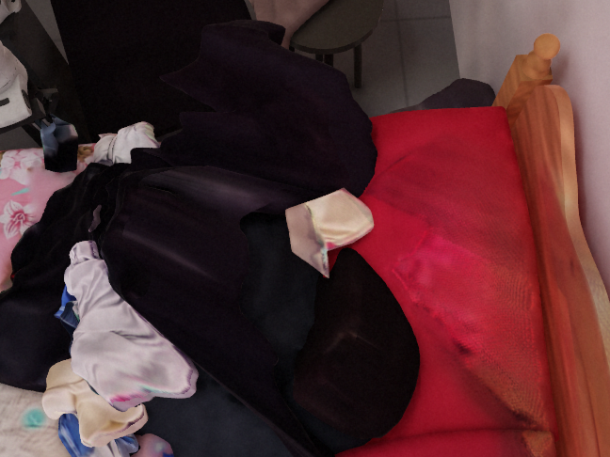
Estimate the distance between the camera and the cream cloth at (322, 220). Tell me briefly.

About 4.1 feet from the camera.

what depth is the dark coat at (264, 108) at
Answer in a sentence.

It's 4.2 feet away.

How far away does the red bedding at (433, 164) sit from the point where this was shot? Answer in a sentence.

It's roughly 4.2 feet from the lens.

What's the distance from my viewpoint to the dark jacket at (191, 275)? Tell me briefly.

3.6 feet.

